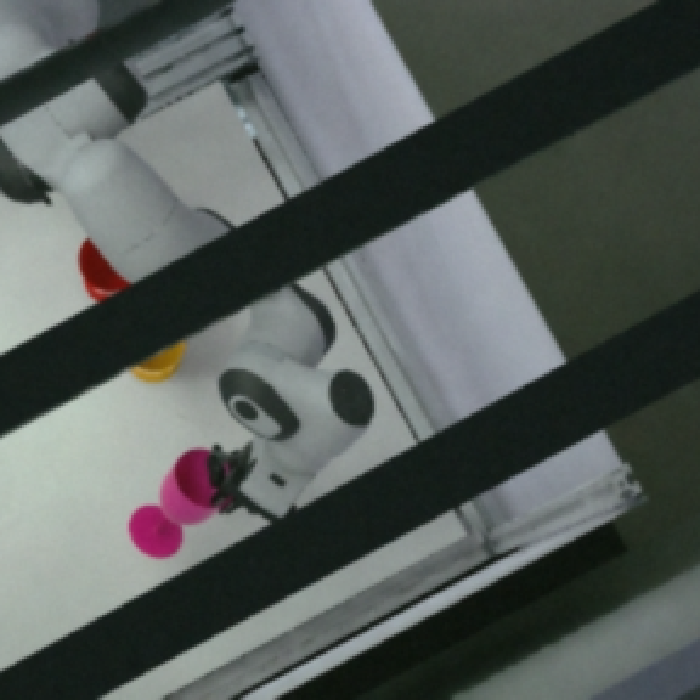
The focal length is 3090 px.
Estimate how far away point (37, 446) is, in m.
4.16
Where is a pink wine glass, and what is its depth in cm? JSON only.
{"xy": [166, 533], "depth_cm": 400.6}
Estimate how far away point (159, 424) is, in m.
4.17
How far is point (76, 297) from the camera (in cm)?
418.7
